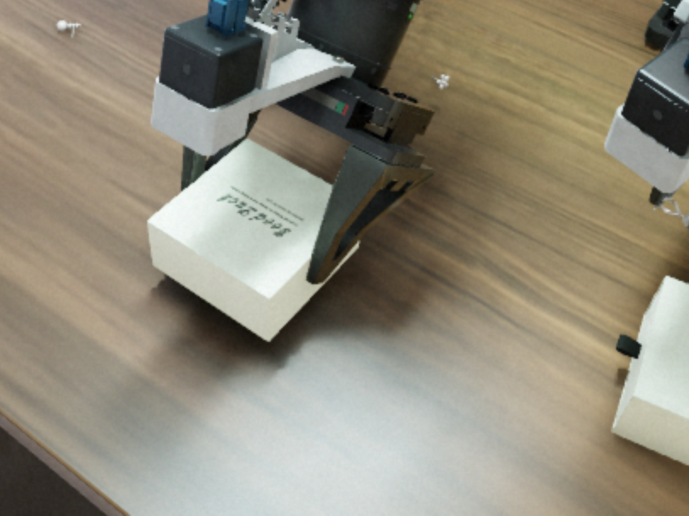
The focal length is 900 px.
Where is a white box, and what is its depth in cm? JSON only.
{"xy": [249, 271], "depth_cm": 42.5}
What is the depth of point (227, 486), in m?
0.406
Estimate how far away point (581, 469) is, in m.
0.420
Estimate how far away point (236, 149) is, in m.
0.483
